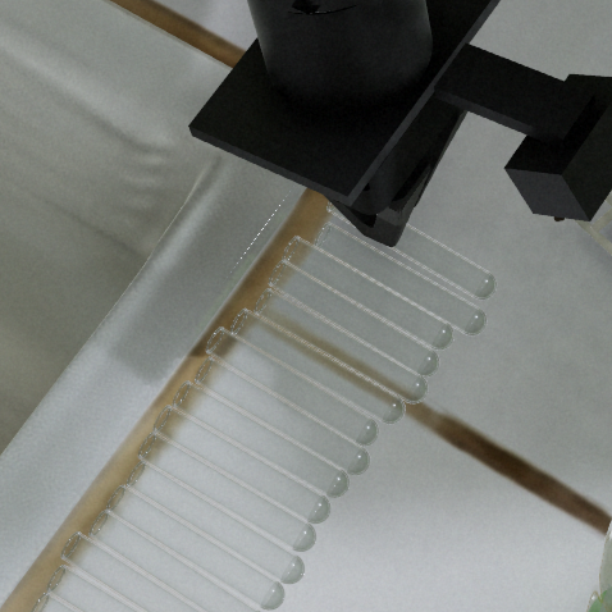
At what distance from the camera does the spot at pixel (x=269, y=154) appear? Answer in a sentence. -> From the lens, the spot at pixel (x=269, y=154) is about 687mm away.
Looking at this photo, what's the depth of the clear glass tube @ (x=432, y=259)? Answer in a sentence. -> The picture puts the clear glass tube @ (x=432, y=259) at a depth of 779mm.
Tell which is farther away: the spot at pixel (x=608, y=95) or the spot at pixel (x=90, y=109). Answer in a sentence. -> Depth comparison of the spot at pixel (x=608, y=95) and the spot at pixel (x=90, y=109): the farther is the spot at pixel (x=90, y=109).
